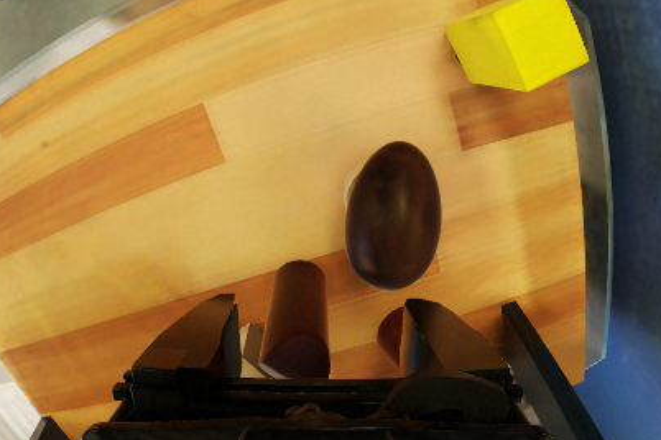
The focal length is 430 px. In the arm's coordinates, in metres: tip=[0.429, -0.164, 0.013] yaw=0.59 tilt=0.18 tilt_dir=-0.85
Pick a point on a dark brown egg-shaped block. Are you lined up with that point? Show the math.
Dark brown egg-shaped block: pixel (397, 191)
Going straight down, the gripper lands at: (319, 239)
Gap right in the image ≈ 0.028 m
Gap up in the image ≈ 0.039 m
Image right, in the arm's axes = (cos(yaw), sin(yaw)) = (cos(0.59), sin(0.59)) = (0.831, 0.556)
Image up, in the arm's axes = (-sin(yaw), cos(yaw)) = (-0.556, 0.831)
Move = gap right × image right + gap up × image up = 0.028 × (0.831, 0.556) + 0.039 × (-0.556, 0.831) = (0.002, 0.048) m
New position = tip + move = (0.429, -0.164) + (0.002, 0.048) = (0.431, -0.116) m
Length of the move = √(0.002² + 0.048²) = 0.048 m
Lined up (within 0.02 m)? 0.048 ≥ 0.02, so no
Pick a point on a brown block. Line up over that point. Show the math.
Brown block: pixel (286, 330)
Going straight down, the gripper lands at: (319, 239)
Gap right in the image ≈ -0.013 m
Gap up in the image ≈ -0.010 m
Image right, in the arm's axes = (cos(yaw), sin(yaw)) = (cos(0.59), sin(0.59)) = (0.831, 0.556)
Image up, in the arm's axes = (-sin(yaw), cos(yaw)) = (-0.556, 0.831)
Move = gap right × image right + gap up × image up = -0.013 × (0.831, 0.556) + (-0.010) × (-0.556, 0.831) = (-0.005, -0.016) m
New position = tip + move = (0.429, -0.164) + (-0.005, -0.016) = (0.424, -0.180) m
Length of the move = √((-0.005)² + (-0.016)²) = 0.017 m
Already lined up (within 0.02 m)? 0.017 < 0.02, so yes
